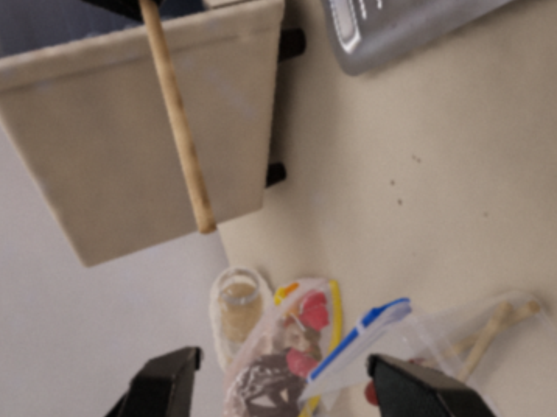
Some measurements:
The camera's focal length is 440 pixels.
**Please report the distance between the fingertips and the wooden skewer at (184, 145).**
2.6 inches

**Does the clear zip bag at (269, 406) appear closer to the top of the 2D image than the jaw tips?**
no

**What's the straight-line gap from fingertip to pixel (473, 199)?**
5.1 inches

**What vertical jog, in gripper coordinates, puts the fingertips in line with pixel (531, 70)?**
2.5 inches up

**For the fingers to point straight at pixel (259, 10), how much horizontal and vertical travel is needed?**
0.2 inches left, then 3.7 inches up

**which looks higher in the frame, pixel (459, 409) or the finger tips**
the finger tips

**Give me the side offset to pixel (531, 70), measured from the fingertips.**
3.2 inches right

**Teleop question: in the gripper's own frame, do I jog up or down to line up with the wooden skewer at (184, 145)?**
up

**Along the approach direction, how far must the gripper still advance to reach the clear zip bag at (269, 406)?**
9.1 inches

